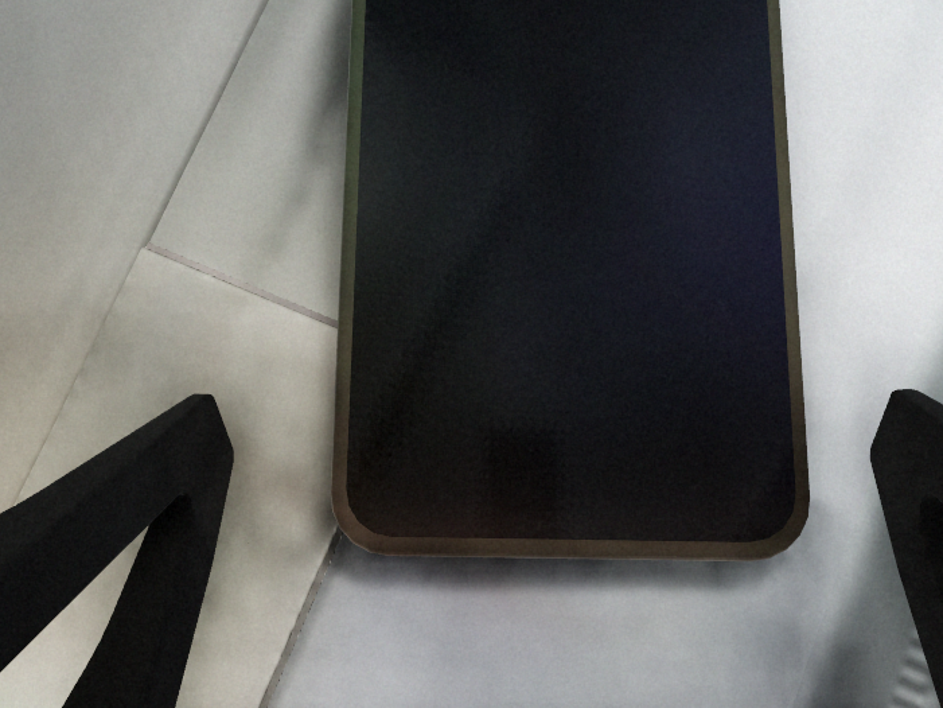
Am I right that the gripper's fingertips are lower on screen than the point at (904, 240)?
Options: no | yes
yes
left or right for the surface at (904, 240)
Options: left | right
right
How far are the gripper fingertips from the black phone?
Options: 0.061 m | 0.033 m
0.033 m
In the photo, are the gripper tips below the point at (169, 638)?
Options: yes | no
no
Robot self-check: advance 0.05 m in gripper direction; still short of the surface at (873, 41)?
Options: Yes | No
Yes
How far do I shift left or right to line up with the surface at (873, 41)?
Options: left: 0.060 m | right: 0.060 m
right: 0.060 m
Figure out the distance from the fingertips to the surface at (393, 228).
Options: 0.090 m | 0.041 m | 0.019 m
0.041 m
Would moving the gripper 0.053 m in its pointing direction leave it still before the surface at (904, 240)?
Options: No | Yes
No
